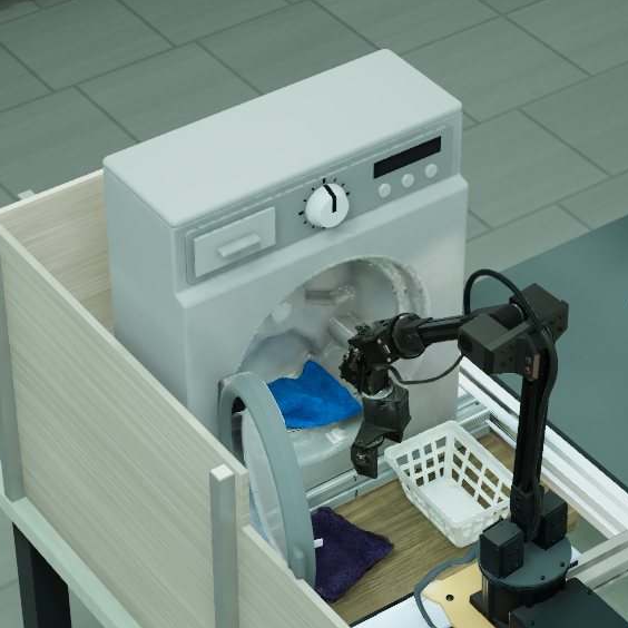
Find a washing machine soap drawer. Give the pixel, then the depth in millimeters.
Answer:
[222, 249], 2490 millimeters

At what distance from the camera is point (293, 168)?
251.6cm

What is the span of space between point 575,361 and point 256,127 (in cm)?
80.8

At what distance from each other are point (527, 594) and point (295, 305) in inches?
18.81

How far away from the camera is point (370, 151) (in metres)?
2.56

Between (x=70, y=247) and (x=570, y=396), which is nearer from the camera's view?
(x=70, y=247)

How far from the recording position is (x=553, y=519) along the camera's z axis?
247.5 cm

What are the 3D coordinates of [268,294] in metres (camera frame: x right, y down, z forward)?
(-0.048, -0.021, 2.561)

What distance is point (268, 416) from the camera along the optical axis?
7.962ft

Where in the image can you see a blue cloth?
[303, 392]

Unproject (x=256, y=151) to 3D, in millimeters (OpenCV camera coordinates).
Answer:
(-61, -171, 2540)

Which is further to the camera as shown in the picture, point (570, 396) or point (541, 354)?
point (570, 396)

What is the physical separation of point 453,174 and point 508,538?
44.3cm

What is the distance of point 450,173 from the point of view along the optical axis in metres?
2.65

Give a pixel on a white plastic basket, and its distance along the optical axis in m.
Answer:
[432,496], 2.823 m

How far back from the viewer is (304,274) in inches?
101.48

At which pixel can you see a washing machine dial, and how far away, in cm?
(329, 203), 253.5 cm

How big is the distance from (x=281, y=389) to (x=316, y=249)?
25.4 centimetres

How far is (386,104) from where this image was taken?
2.61 metres

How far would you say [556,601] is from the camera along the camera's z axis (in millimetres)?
2488

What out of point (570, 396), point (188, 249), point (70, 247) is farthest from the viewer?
point (570, 396)
